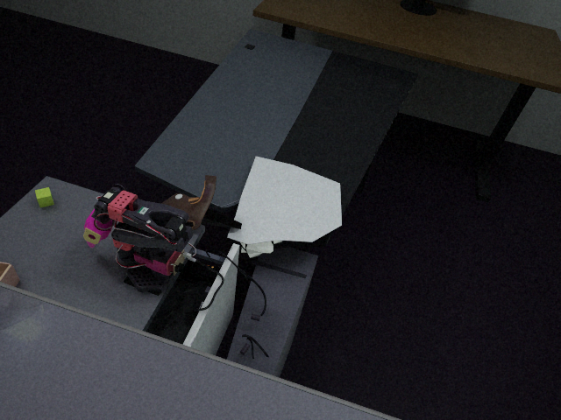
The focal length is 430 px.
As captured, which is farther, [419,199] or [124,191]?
[419,199]

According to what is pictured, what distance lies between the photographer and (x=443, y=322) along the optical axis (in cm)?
179.5

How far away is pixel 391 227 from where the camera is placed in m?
2.155

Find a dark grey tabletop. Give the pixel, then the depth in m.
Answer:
(332, 141), 1.524 m

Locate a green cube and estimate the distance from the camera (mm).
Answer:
(43, 194), 973 mm

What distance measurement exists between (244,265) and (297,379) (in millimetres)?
536

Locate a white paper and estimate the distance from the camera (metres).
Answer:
[251, 248], 1.096 metres

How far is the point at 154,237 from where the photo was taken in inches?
30.73

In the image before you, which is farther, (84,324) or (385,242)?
(385,242)

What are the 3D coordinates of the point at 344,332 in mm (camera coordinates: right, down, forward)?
(255, 484, 1704)

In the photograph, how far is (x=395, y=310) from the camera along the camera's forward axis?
1.807m

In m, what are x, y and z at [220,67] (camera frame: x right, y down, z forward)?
(-0.251, -0.595, 1.797)

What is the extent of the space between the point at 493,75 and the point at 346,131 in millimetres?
823

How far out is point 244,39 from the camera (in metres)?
2.014

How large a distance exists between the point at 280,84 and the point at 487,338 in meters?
1.349

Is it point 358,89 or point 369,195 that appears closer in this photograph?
point 358,89

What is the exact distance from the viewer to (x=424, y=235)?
84.32 inches

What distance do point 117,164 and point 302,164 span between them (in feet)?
4.014

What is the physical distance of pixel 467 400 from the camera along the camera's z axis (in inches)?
61.83

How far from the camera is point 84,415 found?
1.506ft
